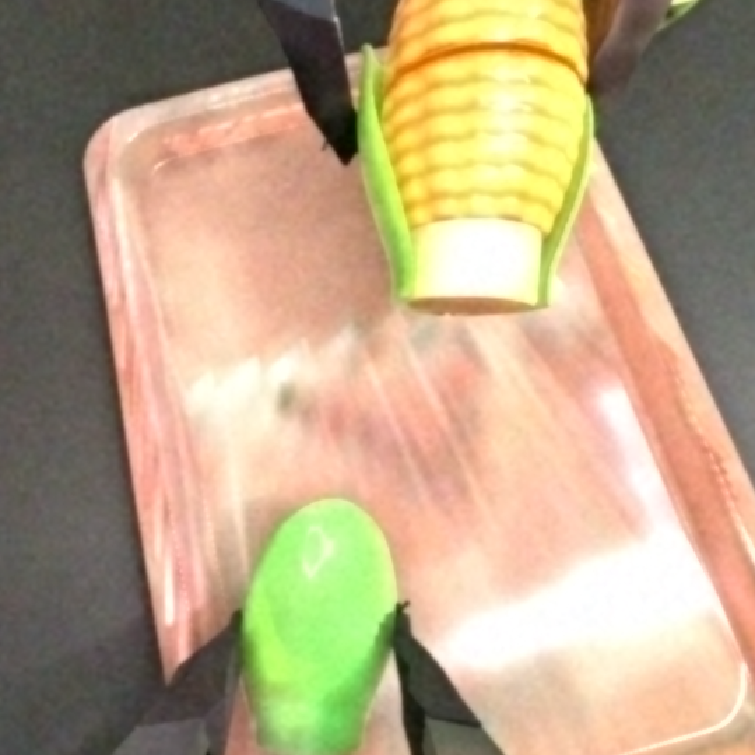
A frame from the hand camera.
> What is the lateral distance, with direction, from the gripper tips to the yellow corn at pixel column 445, row 193? (in mm)
Right 23 mm
> Along the approach direction, how far must the gripper still advance to reach the yellow corn at pixel column 445, row 193? (in mm)
23 mm
